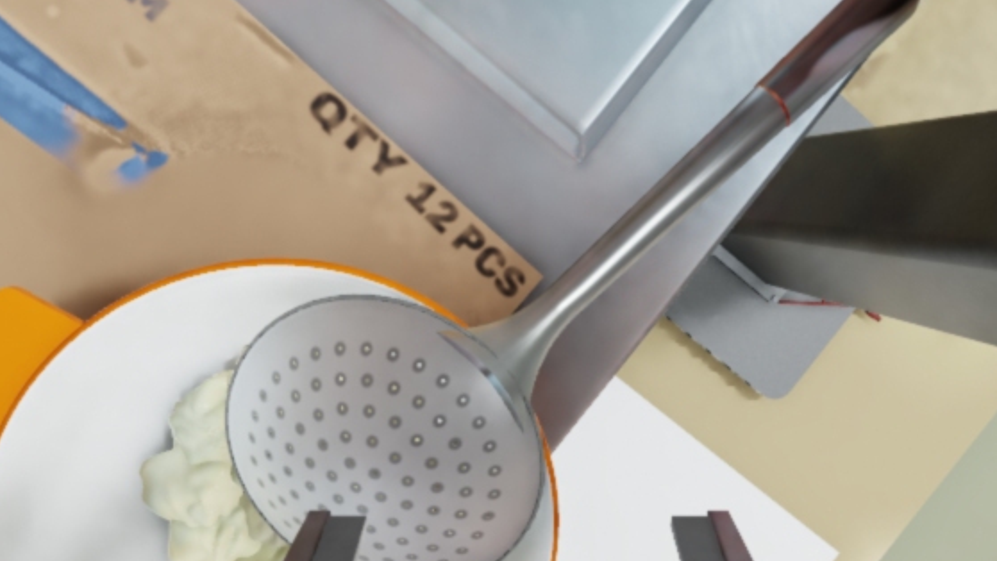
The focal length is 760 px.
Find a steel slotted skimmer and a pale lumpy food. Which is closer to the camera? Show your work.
Steel slotted skimmer: pixel (502, 365), depth ≈ 26.7 cm
Pale lumpy food: pixel (217, 542), depth ≈ 31.1 cm
Comparison: 26.7 < 31.1
Closer: steel slotted skimmer
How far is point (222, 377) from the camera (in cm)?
31.6
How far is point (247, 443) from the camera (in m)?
0.290
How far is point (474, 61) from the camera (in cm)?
33.0
